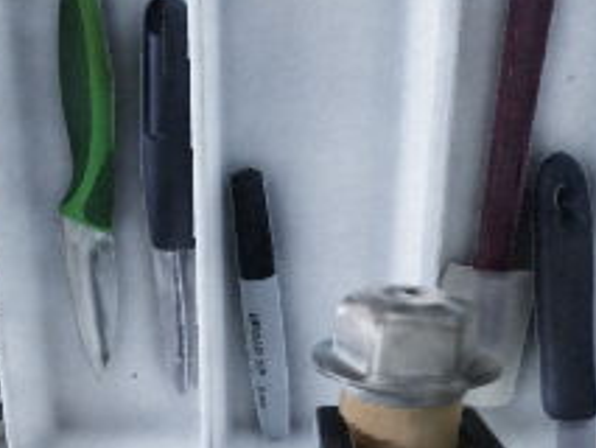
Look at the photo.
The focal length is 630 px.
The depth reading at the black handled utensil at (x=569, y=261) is 30 cm.
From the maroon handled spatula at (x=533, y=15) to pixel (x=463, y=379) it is 20 cm.
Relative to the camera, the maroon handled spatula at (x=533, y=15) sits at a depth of 28 cm.
